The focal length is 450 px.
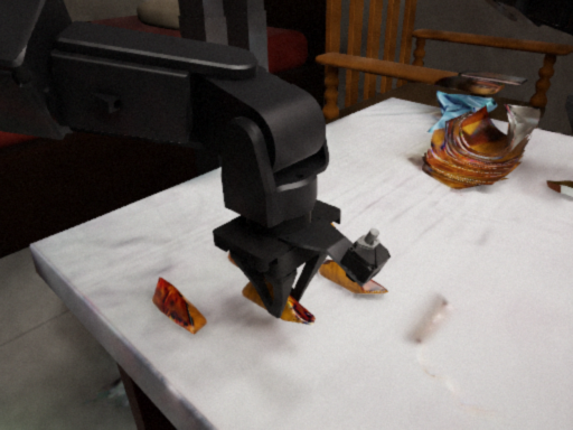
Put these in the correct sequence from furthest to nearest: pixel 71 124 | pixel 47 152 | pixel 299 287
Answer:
pixel 47 152
pixel 299 287
pixel 71 124

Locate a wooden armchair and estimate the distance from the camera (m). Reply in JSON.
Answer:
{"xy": [422, 85], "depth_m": 1.820}

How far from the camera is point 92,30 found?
1.139ft

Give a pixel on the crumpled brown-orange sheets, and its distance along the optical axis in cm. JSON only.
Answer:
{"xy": [471, 128], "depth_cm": 80.0}

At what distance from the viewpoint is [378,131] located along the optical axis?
0.95m

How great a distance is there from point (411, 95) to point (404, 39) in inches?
9.59

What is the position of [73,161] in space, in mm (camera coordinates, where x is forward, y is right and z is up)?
(1537, -730, 182)

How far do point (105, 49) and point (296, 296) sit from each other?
0.884 feet

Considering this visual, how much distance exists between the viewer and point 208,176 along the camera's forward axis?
0.79 meters

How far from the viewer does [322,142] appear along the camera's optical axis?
360 mm

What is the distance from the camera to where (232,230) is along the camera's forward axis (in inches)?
15.04

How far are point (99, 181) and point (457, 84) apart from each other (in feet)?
4.06

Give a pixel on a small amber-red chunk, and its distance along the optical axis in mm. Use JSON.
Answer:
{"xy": [297, 312], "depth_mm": 425}

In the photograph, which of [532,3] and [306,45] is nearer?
[532,3]

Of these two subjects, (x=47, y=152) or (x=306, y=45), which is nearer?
(x=47, y=152)

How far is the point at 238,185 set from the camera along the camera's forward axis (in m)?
0.35

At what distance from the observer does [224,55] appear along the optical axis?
352mm

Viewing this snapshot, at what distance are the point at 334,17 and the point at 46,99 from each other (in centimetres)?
124.6

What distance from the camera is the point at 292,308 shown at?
1.396 feet

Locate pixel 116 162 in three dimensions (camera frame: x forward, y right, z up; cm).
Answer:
(165.7, -62.5, 19.2)
